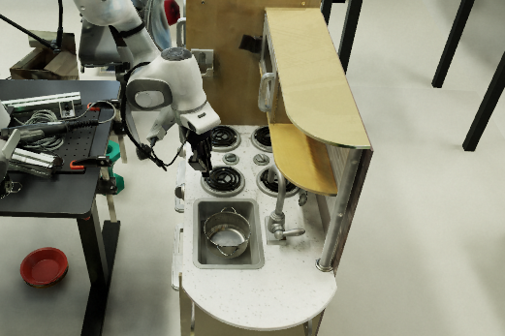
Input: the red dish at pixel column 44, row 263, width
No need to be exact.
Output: 0.2 m, roughly.
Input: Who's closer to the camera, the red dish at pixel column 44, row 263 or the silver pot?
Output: That's the silver pot.
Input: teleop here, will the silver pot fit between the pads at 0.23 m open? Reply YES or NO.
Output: YES
